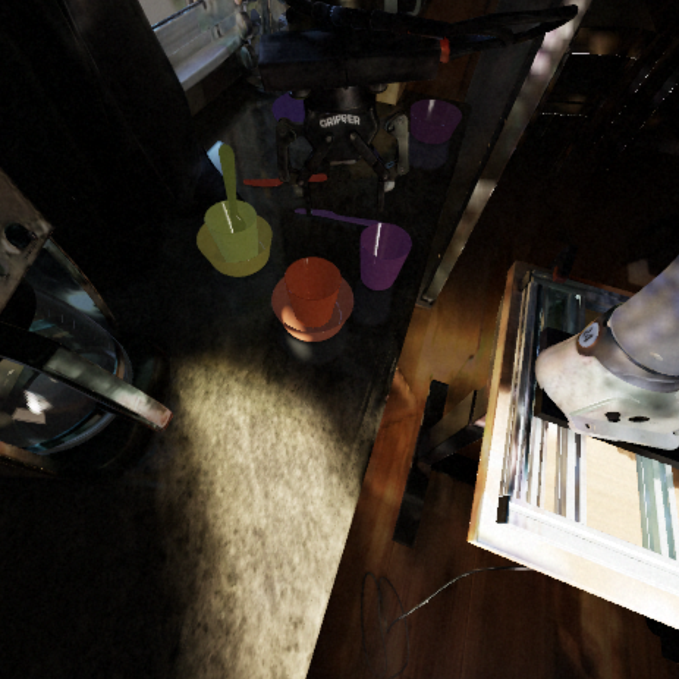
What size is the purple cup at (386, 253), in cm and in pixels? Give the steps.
Physical span ~ 10.1 cm
Opposite edges: (386, 222), (386, 288)
Span in the image = 288 - 222 = 66 px
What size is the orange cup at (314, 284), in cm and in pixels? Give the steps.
Physical span ~ 9.7 cm
Opposite edges: (305, 258), (327, 322)
Span in the image = sqrt((327 - 305)**2 + (322 - 258)**2) = 68 px
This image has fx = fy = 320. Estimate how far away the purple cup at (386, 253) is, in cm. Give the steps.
Distance from the camera = focal length * physical span / span in the image = 320 * 10.1 / 66 = 49.0 cm
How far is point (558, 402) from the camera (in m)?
0.50
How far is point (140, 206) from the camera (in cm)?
57.8
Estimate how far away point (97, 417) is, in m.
0.34
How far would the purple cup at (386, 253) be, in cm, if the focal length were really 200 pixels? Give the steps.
Distance from the camera = focal length * physical span / span in the image = 200 * 10.1 / 66 = 30.6 cm
